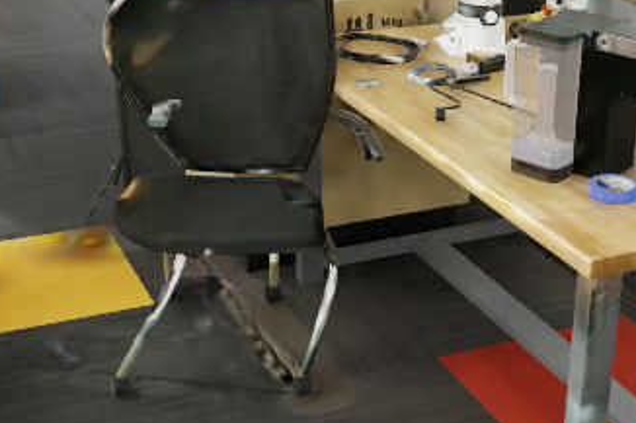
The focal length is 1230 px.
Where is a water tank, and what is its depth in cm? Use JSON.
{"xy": [555, 131], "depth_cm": 246.5}
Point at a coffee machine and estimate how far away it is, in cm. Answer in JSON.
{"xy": [603, 98], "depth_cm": 245.8}
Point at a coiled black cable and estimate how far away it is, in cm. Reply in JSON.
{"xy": [408, 43], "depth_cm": 337.3}
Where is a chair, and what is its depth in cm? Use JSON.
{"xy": [229, 76], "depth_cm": 315.0}
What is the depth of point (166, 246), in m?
2.848
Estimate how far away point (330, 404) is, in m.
3.100
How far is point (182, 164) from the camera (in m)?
3.143
